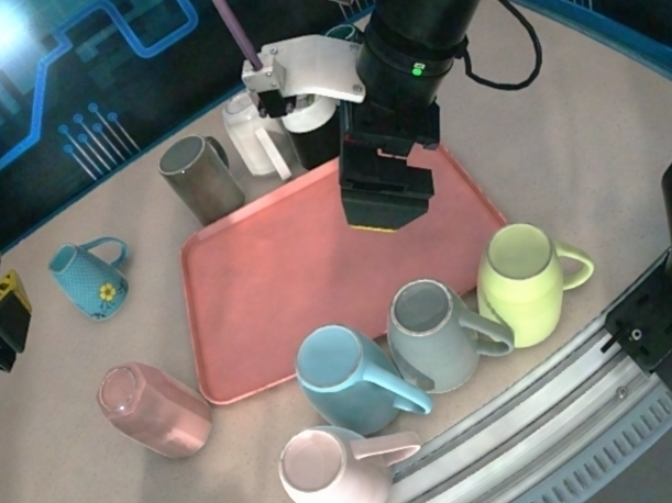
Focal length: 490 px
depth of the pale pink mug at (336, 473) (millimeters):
332
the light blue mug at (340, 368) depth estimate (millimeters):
381
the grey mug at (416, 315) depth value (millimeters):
390
